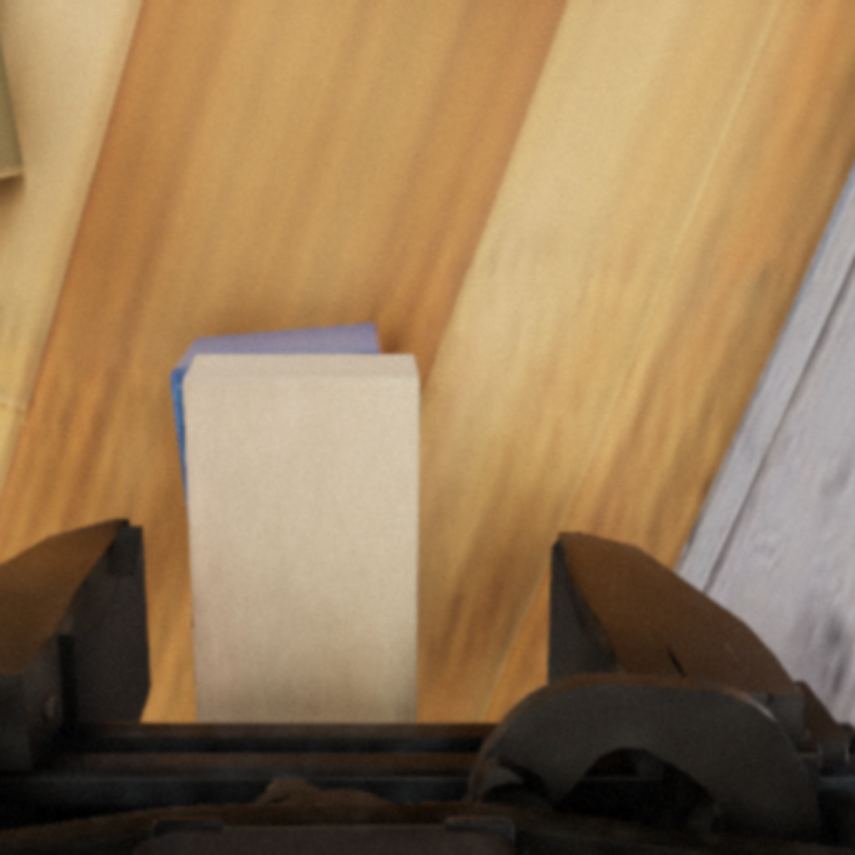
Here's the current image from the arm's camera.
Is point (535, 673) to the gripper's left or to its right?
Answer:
right
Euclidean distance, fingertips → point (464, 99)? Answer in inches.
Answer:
3
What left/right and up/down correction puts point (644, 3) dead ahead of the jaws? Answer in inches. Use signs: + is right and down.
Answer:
2, -3
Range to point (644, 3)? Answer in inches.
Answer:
7
